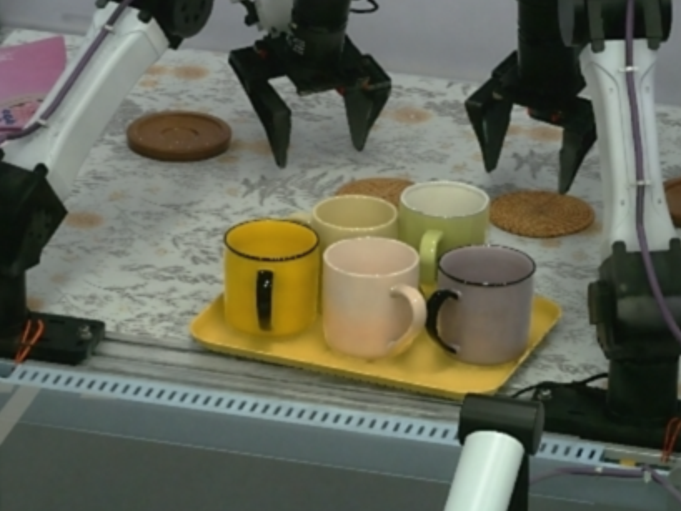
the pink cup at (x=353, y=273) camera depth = 11.8 ft
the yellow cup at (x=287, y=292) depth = 12.0 ft
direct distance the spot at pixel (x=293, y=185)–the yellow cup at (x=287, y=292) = 1.2 ft
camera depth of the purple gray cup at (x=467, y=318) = 11.8 ft
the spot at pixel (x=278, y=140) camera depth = 13.1 ft
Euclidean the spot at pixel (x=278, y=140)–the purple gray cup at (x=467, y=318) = 1.5 ft
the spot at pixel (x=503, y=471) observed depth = 9.3 ft
